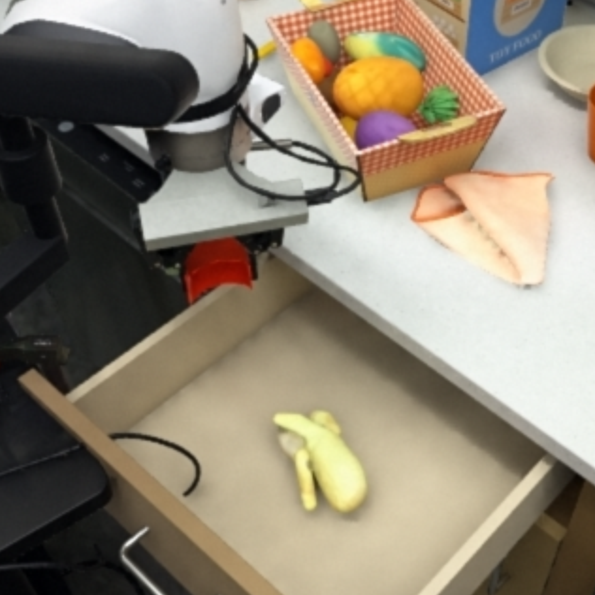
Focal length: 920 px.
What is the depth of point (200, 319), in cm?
100.5
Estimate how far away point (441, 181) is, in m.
1.059
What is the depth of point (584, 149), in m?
1.106
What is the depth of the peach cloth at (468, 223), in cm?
99.9
